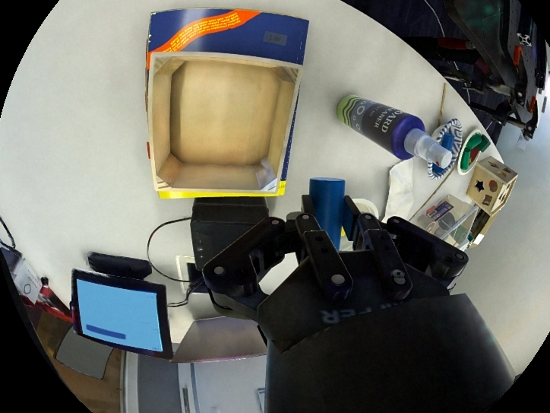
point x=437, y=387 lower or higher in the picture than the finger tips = lower
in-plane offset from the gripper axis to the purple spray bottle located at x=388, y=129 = 2.9 inches to the right / 2.4 inches up
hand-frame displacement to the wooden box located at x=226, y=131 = 4.0 inches to the left / 2.1 inches up / 3.2 inches forward
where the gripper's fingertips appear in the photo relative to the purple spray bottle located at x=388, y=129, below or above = below
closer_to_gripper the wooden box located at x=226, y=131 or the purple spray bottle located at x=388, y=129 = purple spray bottle
